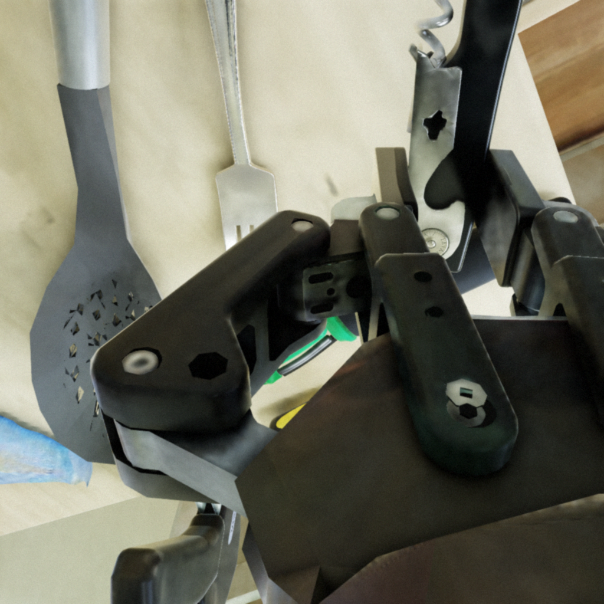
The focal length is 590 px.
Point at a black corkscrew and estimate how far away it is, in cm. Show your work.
Position in the image: (464, 123)
Endpoints: (408, 117), (491, 136)
Size in pixels = √((491 − 408)² + (136 − 117)²) = 85 px
True size ≈ 2.2 cm
Depth = focal length × true size / size in pixels = 590 × 2.2 / 85 = 15.3 cm
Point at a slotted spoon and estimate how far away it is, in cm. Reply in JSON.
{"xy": [108, 248], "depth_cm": 26.0}
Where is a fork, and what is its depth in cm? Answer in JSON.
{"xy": [258, 194], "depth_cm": 24.9}
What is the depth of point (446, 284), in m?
0.096
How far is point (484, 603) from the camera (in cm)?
4.1
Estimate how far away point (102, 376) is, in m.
0.085
